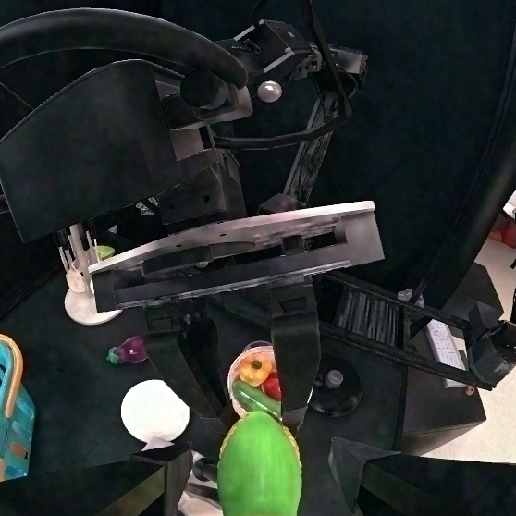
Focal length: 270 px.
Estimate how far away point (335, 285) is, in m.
0.608
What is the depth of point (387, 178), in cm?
47.7
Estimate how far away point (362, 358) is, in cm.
45.4
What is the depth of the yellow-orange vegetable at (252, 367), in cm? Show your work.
Physical size ~ 4.2 cm
Opposite edges: (244, 358), (265, 380)
Apparent size = sqrt((265 - 244)**2 + (380 - 358)**2) = 30 px
Distance from the camera = focal length * physical size / apparent size = 270 * 4.2 / 30 = 37.8 cm
